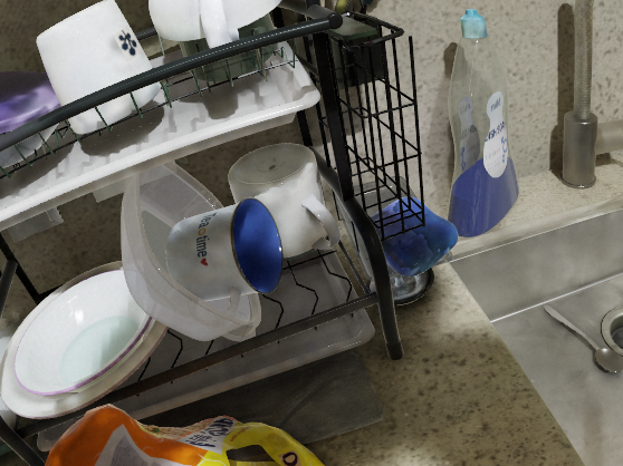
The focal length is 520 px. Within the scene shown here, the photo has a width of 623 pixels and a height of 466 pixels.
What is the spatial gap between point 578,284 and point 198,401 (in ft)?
1.89

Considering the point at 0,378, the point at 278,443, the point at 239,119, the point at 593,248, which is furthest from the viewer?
the point at 593,248

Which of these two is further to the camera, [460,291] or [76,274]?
[76,274]

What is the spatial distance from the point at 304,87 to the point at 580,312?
0.54 metres

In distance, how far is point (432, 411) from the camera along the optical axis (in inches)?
17.47

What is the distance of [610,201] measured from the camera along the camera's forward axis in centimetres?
65.3

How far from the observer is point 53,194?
370 millimetres

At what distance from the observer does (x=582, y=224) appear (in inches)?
25.92

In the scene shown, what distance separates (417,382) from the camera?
476mm

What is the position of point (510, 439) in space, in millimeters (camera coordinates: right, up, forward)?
(171, -178, 397)

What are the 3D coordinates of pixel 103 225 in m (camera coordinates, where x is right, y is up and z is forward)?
(-0.280, 0.016, 0.662)

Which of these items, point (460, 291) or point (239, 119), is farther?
point (460, 291)

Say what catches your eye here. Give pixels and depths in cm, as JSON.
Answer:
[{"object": "mug", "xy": [306, 210], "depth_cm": 55.2}]

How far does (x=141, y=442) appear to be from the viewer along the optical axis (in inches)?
13.53

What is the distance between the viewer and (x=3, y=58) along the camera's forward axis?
52.2 centimetres

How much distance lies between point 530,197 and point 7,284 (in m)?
0.70

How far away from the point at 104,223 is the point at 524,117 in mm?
598

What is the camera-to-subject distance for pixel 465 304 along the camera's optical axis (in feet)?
1.80
